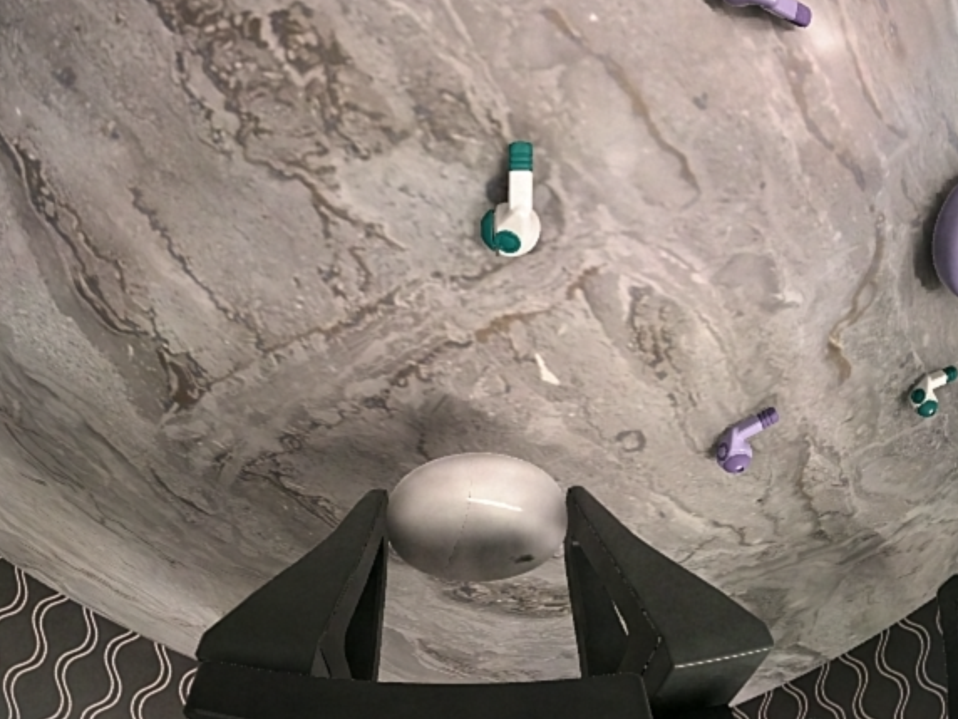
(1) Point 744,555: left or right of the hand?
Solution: Right
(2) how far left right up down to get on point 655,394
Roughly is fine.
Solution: Right: 7 centimetres, up: 1 centimetre
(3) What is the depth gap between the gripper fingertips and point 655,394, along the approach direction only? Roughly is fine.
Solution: 5 centimetres
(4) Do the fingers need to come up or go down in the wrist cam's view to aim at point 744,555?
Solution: Down
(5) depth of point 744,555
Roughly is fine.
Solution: 25 centimetres
